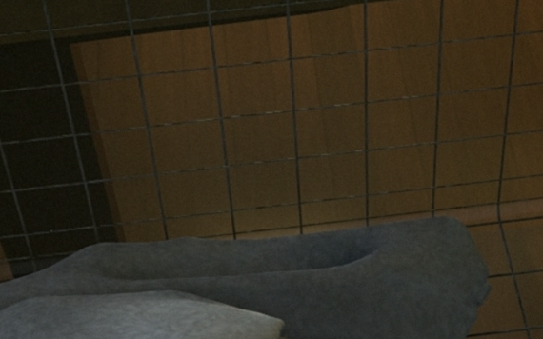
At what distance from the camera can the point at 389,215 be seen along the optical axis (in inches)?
26.84

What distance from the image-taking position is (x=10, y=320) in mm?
539

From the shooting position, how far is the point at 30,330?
0.522 meters

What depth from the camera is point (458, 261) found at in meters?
0.631

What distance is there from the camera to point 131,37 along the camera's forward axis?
0.580 meters

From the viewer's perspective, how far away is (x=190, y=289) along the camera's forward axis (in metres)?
0.582

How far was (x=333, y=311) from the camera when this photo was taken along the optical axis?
1.962ft

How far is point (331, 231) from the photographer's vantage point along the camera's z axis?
2.116 ft
